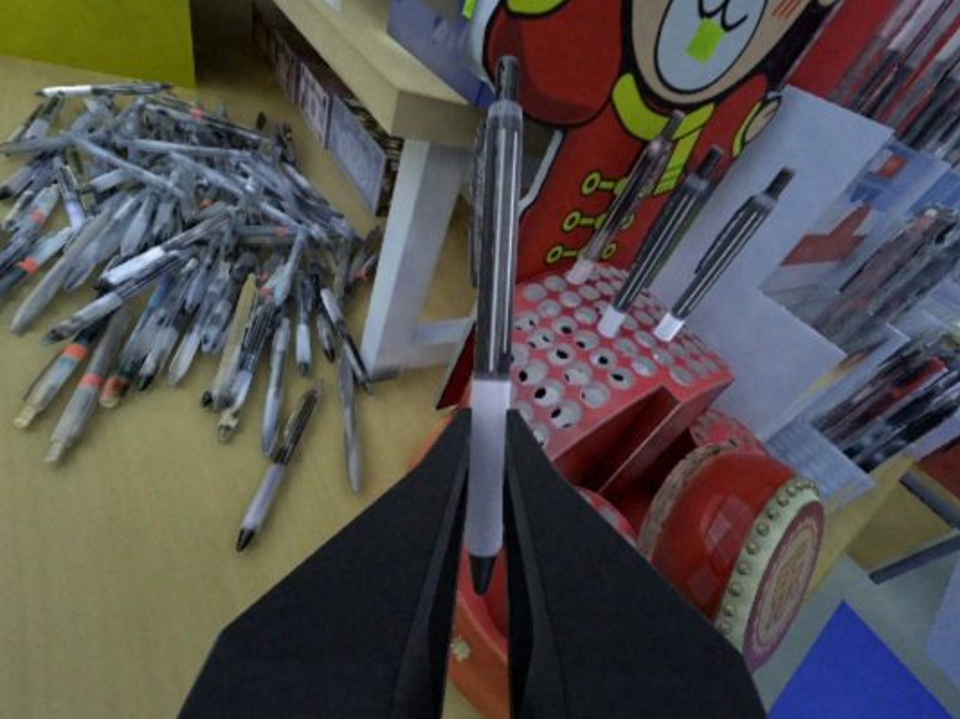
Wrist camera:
1. In the direction the gripper is pointing, how far off is the loose pen at (x=80, y=346) (millimetres)?
That'd be 166 millimeters.
2. If you want to line up with the loose pen at (x=80, y=346), is it a left or a right move?
Left!
